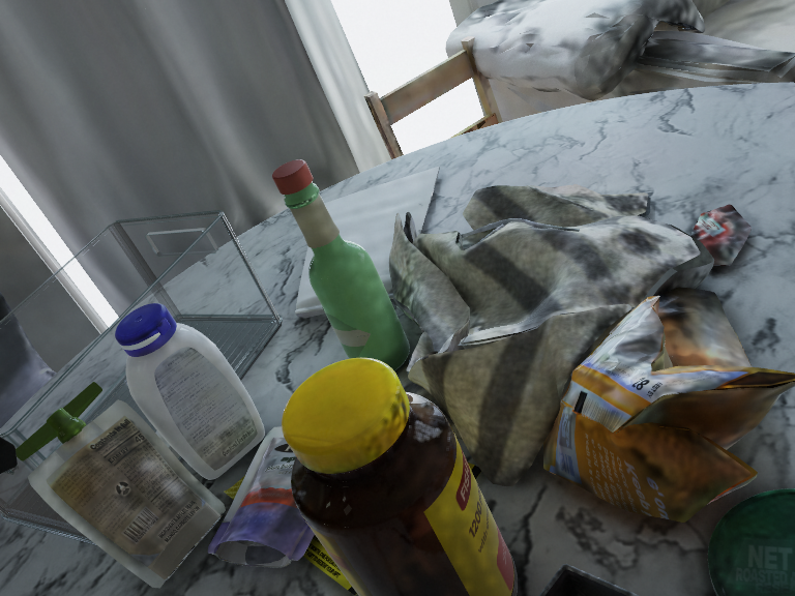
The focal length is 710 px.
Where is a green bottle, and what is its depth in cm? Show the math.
Position in the image: (340, 259)
Endpoints: (315, 294), (374, 265)
Size in the image = √((374 - 315)² + (294 - 265)²) = 66 px
Real size ≈ 4.9 cm
Depth = focal length · real size / size in the image = 710 · 4.9 / 66 = 52.7 cm
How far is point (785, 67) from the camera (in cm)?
113.5
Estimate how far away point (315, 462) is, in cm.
29.4
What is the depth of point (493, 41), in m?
1.510
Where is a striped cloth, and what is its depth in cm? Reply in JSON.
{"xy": [507, 265], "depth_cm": 52.9}
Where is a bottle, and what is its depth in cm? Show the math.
Position in the image: (216, 405)
Endpoints: (156, 429), (233, 371)
Size in the image = √((233 - 156)² + (429 - 371)²) = 96 px
Real size ≈ 6.7 cm
Depth = focal length · real size / size in the image = 710 · 6.7 / 96 = 49.6 cm
